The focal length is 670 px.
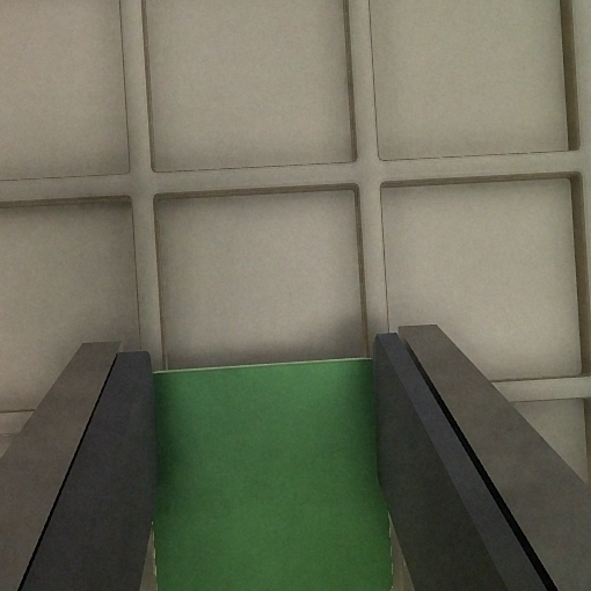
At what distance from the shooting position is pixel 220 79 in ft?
0.300

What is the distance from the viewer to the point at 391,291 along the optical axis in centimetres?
9.1

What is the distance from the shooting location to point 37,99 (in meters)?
0.090

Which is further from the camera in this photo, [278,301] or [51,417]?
[278,301]

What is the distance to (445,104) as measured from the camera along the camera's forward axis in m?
0.093

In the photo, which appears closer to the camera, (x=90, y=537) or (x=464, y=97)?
(x=90, y=537)

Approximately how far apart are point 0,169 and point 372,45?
0.052 m

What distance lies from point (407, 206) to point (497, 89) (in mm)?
20

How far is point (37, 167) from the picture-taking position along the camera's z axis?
8.9 cm

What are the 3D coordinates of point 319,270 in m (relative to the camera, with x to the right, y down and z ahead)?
(0.003, -0.003, 0.090)

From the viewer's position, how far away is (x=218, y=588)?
0.229 ft

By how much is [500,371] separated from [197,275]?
4.3 centimetres

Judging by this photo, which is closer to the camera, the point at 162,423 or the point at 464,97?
the point at 162,423

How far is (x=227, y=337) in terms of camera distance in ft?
0.292

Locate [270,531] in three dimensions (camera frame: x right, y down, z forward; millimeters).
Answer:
(-3, 25, 71)

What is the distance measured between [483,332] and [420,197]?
0.020 metres

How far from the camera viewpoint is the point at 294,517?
0.232ft
